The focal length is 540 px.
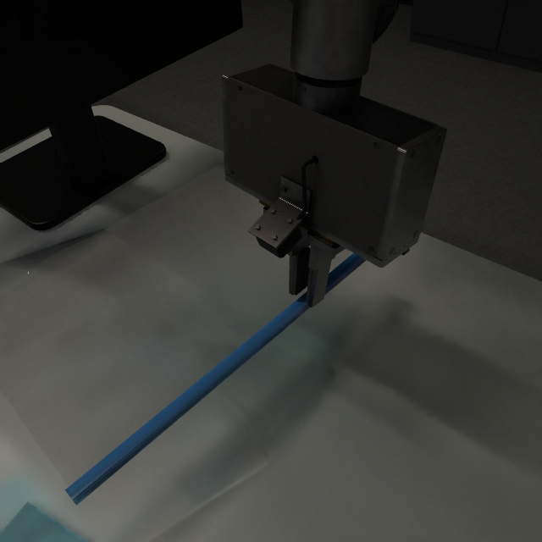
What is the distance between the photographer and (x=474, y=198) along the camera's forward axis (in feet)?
6.007

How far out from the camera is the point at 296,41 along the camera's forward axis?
31.2cm

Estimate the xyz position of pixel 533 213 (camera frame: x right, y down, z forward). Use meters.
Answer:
(0.852, -0.186, 1.759)

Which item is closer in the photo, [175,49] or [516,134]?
[175,49]

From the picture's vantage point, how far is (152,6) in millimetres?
603

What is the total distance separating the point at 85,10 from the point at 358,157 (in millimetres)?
382

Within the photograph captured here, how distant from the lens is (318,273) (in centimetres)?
41.7

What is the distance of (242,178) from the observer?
1.335ft

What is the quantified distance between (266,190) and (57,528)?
288 millimetres

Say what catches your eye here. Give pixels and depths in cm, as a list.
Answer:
- blue slide bar (106,471): 35.6 cm

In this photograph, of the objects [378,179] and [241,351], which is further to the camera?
[241,351]

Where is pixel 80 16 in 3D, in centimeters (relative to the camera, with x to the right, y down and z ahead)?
(-19.1, -25.5, 54.3)

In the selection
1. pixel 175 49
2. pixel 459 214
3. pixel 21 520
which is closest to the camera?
pixel 21 520

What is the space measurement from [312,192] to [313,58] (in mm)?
86

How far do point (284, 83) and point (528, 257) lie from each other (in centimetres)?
147.2

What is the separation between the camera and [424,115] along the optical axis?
2.229 metres

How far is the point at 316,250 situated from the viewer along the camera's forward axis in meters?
0.398

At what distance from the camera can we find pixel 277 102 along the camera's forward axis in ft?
1.134
